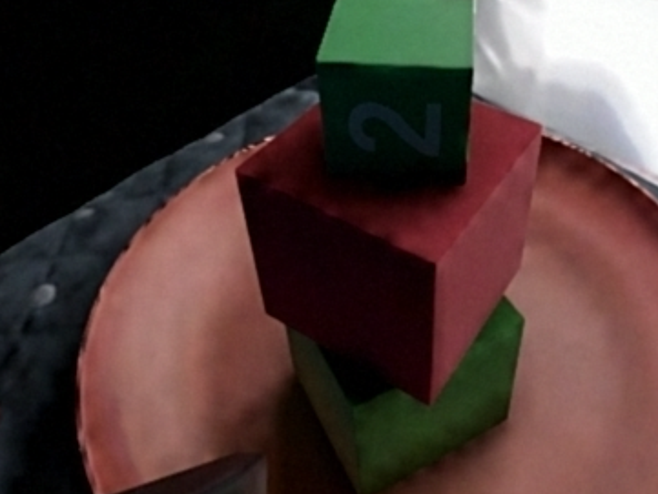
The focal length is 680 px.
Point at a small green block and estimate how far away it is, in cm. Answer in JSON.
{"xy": [378, 39], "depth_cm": 12.8}
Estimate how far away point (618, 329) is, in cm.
22.9
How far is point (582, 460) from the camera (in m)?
0.196
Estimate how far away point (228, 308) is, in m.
0.238
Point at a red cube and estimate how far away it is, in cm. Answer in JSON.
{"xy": [350, 281], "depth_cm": 14.3}
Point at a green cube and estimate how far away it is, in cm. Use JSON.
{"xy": [345, 392], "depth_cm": 15.8}
